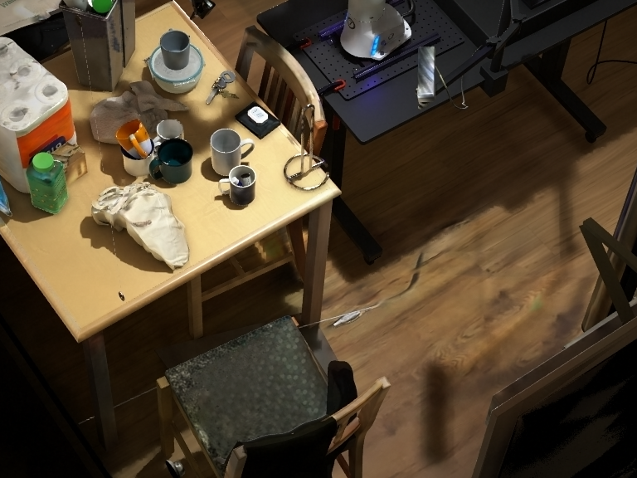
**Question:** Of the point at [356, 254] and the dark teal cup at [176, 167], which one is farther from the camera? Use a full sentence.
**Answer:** As for the dark teal cup at [176, 167] and the point at [356, 254], the farther away is the point at [356, 254].

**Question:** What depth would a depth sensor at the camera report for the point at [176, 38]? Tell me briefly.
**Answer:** The point at [176, 38] sits 14.6 feet from the camera.

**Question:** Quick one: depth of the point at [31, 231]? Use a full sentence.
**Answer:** Seen from the camera, the point at [31, 231] lies at a depth of 13.8 feet.

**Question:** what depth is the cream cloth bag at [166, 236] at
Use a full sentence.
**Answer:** The scene depth at the cream cloth bag at [166, 236] is 13.6 feet.

